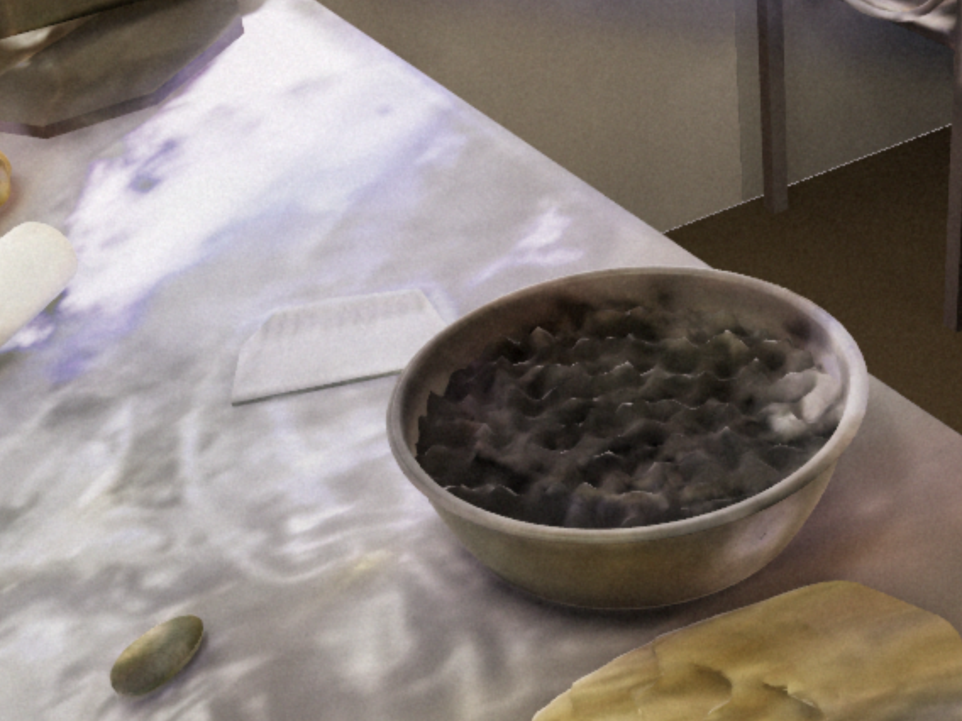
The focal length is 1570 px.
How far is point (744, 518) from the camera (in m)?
0.792
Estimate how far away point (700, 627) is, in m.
0.793
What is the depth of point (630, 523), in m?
0.815
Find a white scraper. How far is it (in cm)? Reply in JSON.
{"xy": [327, 354], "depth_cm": 110.7}
